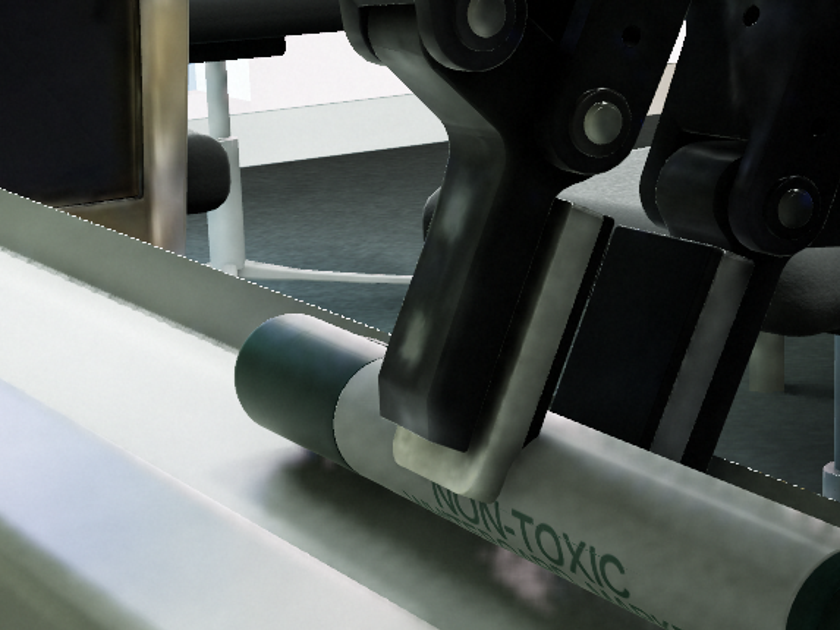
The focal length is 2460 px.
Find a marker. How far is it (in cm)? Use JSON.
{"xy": [782, 626], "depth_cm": 23.7}
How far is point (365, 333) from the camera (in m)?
0.387
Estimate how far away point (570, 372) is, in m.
0.309
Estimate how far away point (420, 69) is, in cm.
27.9
